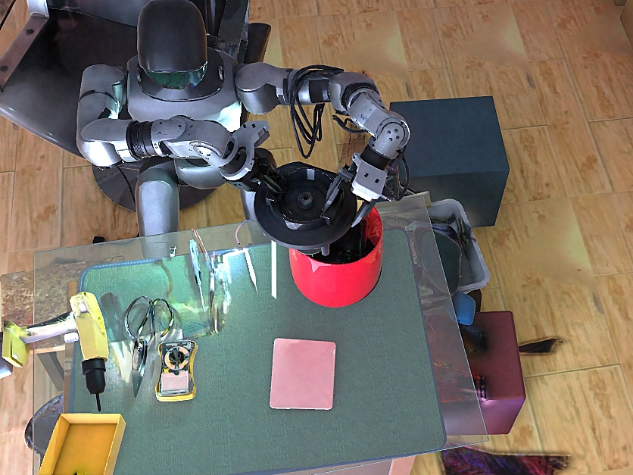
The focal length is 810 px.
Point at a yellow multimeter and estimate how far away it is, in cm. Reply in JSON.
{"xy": [170, 353], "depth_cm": 161.7}
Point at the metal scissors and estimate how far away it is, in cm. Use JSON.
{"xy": [137, 376], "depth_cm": 160.2}
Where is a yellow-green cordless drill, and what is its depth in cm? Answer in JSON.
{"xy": [82, 305], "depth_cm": 161.8}
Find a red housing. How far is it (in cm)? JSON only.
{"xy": [353, 279], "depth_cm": 160.0}
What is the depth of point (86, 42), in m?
2.380
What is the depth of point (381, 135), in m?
1.330
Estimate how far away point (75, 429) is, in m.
1.544
